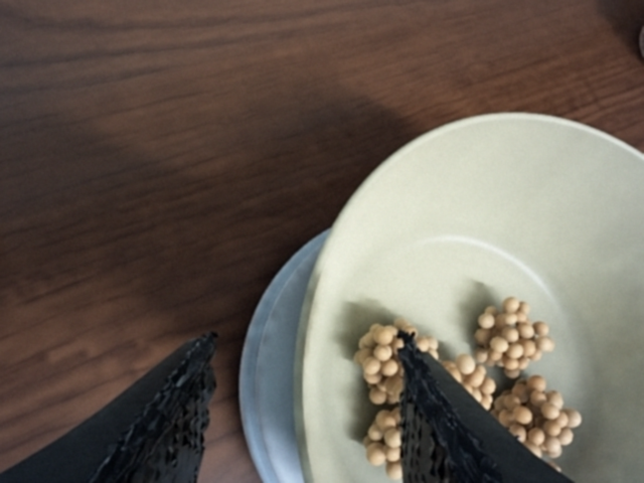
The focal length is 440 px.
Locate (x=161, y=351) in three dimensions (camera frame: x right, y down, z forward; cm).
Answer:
(-7.0, 4.8, 19.1)

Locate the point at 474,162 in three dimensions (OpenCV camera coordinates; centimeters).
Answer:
(5.5, -2.9, 16.0)

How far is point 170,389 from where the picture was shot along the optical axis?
0.205ft

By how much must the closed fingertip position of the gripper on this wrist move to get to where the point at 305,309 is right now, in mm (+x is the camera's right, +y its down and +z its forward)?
(-1, -9, 20)

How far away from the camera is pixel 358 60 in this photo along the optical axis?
0.26 meters

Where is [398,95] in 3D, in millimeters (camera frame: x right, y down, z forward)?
(45, -86, 259)

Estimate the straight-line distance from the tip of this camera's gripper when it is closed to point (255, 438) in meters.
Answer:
0.10

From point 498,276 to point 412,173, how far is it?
0.268ft

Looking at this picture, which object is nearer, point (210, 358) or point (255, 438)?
point (210, 358)

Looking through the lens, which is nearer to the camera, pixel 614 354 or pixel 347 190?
pixel 614 354

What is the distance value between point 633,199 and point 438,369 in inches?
5.32

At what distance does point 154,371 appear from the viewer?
0.07m

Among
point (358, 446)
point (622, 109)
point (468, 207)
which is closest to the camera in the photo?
point (358, 446)

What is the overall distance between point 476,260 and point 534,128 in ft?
0.22

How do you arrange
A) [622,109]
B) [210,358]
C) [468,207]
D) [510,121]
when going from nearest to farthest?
[210,358] → [510,121] → [468,207] → [622,109]

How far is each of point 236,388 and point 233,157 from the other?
11.2 cm

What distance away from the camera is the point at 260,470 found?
0.549 ft

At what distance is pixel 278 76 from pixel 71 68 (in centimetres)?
10.1

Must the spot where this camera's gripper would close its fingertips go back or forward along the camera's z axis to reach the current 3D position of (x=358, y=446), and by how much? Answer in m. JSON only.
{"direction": "forward", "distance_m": 0.076}

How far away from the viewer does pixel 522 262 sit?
20.1 cm

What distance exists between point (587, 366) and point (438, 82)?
176 mm

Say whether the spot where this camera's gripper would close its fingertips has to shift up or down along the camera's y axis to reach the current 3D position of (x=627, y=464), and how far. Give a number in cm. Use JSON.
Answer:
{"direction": "down", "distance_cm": 6.2}

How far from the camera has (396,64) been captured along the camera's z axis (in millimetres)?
264

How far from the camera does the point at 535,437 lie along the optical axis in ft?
0.52

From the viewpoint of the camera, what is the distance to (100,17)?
0.732 ft

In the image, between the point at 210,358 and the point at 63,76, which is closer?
the point at 210,358

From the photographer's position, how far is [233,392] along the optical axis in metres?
0.19
